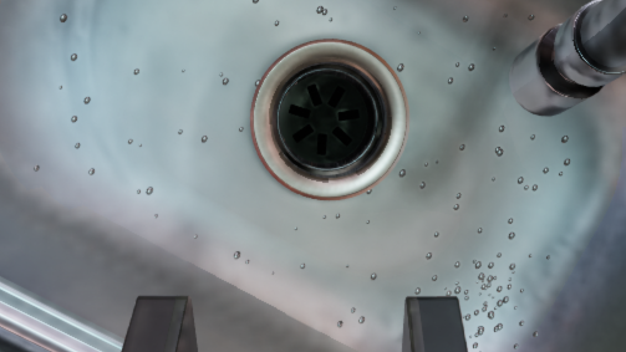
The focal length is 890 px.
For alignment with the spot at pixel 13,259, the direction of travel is left.
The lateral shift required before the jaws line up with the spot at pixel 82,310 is thirteen centimetres to the left.
